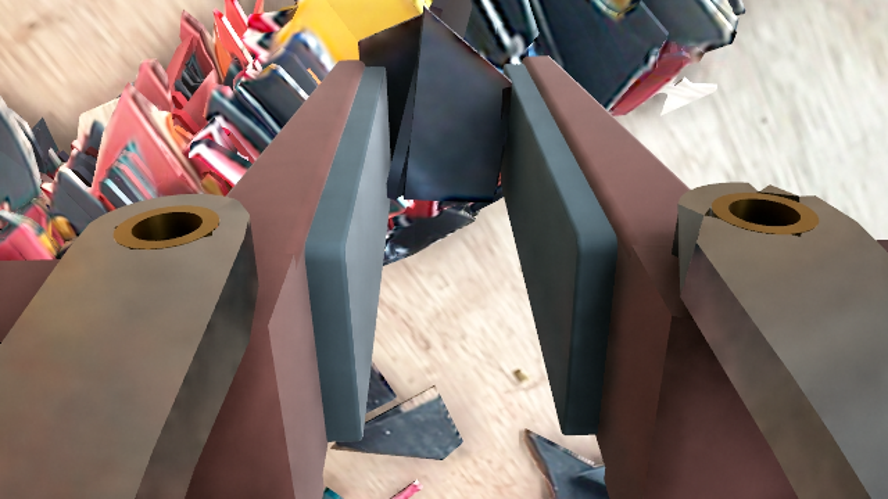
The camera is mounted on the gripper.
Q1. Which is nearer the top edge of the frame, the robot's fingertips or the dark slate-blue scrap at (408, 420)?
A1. The robot's fingertips are closer to the top edge than the dark slate-blue scrap at (408, 420).

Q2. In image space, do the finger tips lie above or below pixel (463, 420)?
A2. In the photo, the finger tips are above pixel (463, 420).

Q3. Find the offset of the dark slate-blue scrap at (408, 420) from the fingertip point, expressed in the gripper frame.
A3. It needs 0.5 inches to the left, 6.1 inches down and 4.4 inches forward.

